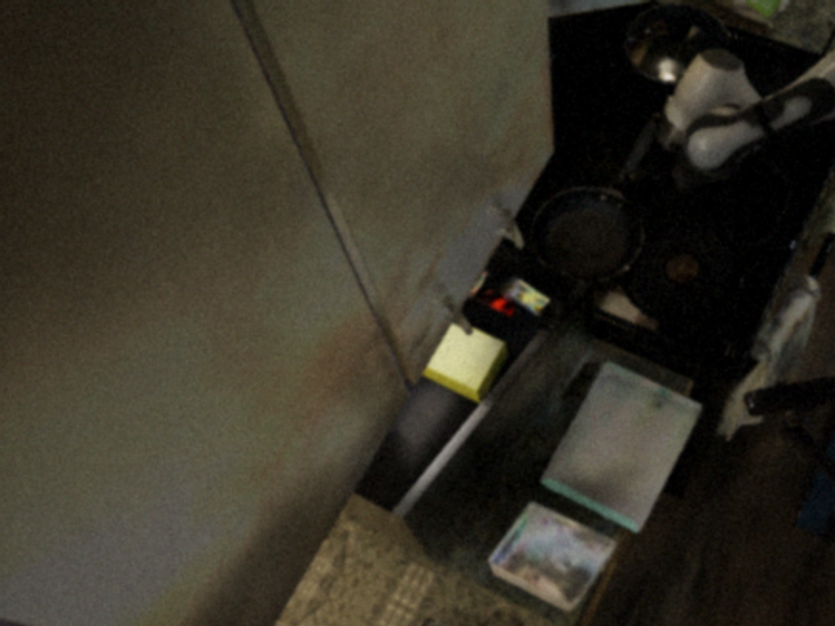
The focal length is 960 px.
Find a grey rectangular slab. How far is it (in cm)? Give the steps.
Location: (631, 475)
Opposite edges: (588, 509), (653, 383)
Size in pixels = √((653 - 588)² + (509 - 383)²) = 142 px
Actual size ≈ 27.2 cm
Depth = focal length × actual size / size in pixels = 960 × 27.2 / 142 = 183.9 cm
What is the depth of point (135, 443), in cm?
71.4
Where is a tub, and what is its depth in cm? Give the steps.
Location: (556, 573)
Opposite edges: (507, 532), (595, 579)
Size in pixels = √((595 - 507)² + (579 - 532)²) = 100 px
Actual size ≈ 16.5 cm
Depth = focal length × actual size / size in pixels = 960 × 16.5 / 100 = 158.4 cm
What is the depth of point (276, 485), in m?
0.975
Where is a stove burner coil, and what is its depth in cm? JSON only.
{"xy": [680, 261], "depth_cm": 185.1}
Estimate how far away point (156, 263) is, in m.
0.648
